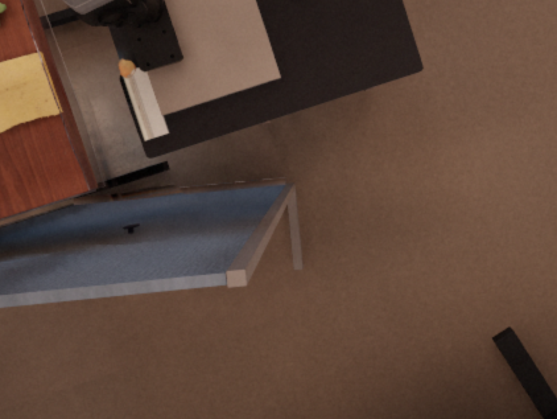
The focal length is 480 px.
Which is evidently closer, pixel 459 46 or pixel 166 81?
pixel 166 81

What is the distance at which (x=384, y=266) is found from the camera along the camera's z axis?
153.3cm

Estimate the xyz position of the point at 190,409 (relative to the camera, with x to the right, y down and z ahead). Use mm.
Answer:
(-262, 618, 1677)

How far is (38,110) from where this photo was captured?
0.806m

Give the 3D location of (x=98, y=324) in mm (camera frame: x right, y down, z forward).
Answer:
(-550, 345, 1658)

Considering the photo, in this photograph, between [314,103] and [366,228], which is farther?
[366,228]

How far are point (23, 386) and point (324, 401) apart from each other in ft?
3.106

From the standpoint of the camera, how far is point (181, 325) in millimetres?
1632

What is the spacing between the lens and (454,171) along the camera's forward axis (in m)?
1.457

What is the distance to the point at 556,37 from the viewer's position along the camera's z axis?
1.350m

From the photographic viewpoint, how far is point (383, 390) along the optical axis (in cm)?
160.4

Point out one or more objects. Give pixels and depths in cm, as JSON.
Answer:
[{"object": "yellow cloth", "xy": [5, 81], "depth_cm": 80.2}]

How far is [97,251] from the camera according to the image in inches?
33.27

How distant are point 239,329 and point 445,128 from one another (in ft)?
2.990

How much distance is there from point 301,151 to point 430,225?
47.4cm

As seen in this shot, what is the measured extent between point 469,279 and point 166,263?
1.121 m

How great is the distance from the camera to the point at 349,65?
0.756 m

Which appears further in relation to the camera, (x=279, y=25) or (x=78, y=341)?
(x=78, y=341)
